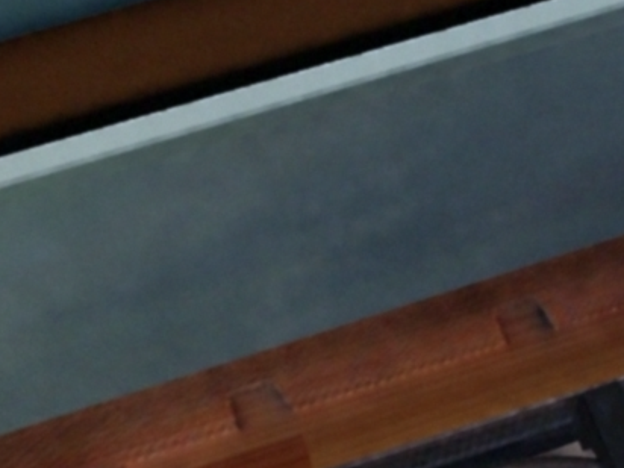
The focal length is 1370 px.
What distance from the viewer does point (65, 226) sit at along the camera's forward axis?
0.681 ft

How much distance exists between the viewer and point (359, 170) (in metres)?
0.223

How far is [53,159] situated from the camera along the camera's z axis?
0.184m

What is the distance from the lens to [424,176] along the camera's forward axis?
0.770 feet

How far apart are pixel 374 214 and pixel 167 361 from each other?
6.5cm

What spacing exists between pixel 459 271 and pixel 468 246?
0.61 inches

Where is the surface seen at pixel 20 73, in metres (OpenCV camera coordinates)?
(-0.048, -0.026, 0.227)

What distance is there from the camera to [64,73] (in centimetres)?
22.6

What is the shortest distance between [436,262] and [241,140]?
9.2cm

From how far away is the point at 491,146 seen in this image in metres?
0.231

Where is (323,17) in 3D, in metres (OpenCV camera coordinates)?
(0.002, -0.036, 0.228)

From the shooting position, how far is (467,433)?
31.2cm

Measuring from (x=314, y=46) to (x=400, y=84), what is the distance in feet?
0.126

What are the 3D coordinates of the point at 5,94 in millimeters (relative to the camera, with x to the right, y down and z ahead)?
(-50, -23, 225)

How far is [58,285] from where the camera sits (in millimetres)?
228

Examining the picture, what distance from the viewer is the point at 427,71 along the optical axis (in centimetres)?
19.1
